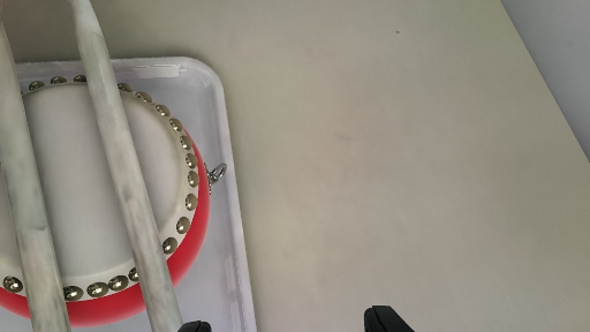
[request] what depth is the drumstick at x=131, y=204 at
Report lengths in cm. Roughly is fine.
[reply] That's 24 cm.
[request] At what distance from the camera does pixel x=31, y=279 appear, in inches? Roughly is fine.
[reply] Estimated at 9 in.
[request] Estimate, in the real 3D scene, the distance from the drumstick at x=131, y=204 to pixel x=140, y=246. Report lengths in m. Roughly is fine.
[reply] The distance is about 0.02 m.
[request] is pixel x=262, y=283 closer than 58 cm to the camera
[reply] yes
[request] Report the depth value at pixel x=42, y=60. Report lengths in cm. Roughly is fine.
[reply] 39 cm from the camera.
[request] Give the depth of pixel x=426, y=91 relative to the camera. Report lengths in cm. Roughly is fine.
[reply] The depth is 45 cm.
